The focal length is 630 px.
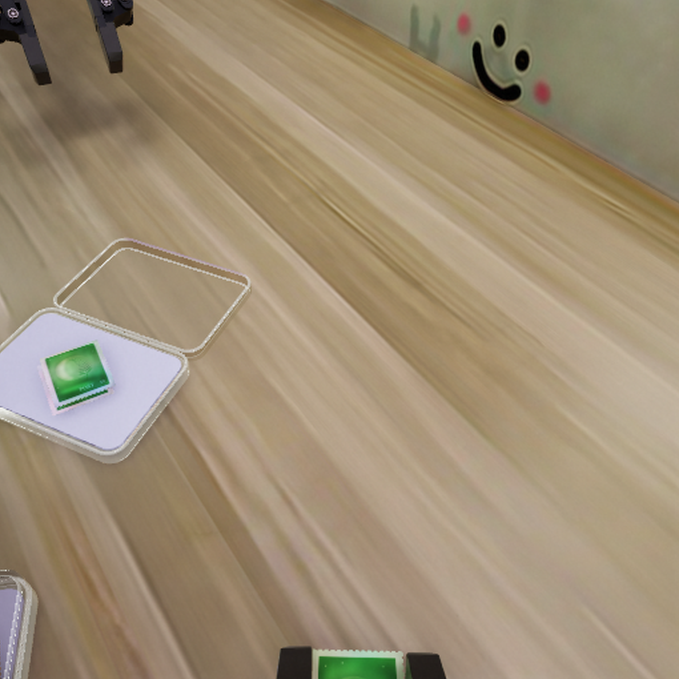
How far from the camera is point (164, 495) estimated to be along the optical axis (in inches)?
9.48

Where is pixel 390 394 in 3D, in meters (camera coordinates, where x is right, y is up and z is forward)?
(0.023, -0.024, 0.278)

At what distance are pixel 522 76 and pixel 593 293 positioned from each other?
199mm

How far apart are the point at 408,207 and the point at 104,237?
174 millimetres

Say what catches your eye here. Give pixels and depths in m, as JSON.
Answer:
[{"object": "hinged plastic container", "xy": [127, 310], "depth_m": 0.305}, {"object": "green stamp", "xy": [71, 377], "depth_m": 0.263}]

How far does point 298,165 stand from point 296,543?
0.25 m

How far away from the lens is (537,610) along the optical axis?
0.710 feet

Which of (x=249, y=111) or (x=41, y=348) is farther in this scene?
(x=249, y=111)

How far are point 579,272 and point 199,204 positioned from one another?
0.22m

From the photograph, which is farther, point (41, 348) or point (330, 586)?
point (41, 348)

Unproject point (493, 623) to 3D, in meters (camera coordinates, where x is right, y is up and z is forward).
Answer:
(0.052, -0.096, 0.213)

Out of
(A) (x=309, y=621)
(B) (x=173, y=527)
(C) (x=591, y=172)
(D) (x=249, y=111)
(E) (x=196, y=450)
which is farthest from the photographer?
(D) (x=249, y=111)

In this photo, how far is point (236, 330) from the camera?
0.30 m

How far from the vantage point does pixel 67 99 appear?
45.0 centimetres

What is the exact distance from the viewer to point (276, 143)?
0.42m

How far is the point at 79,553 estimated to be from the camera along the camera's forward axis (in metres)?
0.22

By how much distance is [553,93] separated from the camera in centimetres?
42.9

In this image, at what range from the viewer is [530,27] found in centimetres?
42.0
